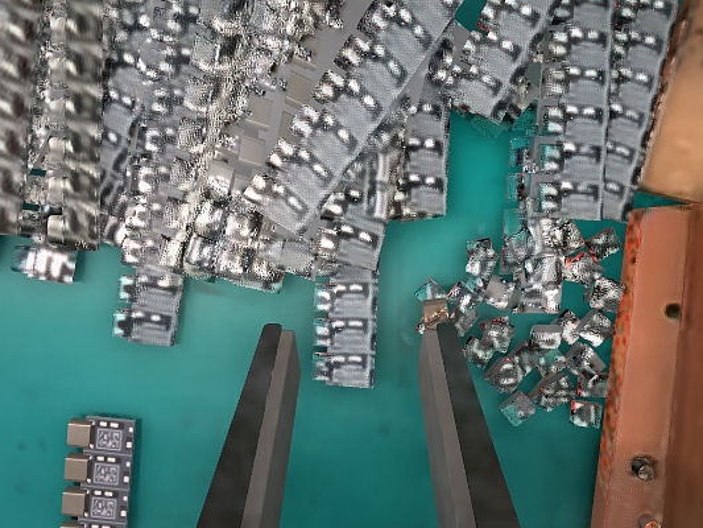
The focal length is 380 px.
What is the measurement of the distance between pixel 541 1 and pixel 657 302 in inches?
3.60

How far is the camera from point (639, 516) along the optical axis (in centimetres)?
11.1

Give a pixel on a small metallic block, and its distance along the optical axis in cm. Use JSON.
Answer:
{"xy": [583, 275], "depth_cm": 10.9}

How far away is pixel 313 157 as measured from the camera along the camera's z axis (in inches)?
4.00

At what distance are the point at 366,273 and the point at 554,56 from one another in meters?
0.081

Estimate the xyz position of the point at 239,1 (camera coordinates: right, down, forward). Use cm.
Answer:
(-3.1, -7.2, 10.6)

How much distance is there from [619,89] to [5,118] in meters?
0.174

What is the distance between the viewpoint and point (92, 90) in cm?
10.7

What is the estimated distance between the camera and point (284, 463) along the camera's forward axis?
0.080 m

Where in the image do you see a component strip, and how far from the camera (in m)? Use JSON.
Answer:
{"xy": [350, 291], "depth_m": 0.114}

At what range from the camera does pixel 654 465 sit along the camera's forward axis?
111mm

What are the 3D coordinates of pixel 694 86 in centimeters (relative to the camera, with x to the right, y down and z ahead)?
(10.1, -5.2, 11.0)

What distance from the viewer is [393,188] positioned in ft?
0.350

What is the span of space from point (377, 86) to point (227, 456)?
0.302 feet

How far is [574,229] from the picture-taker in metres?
0.109

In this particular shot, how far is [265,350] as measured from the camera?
0.086m
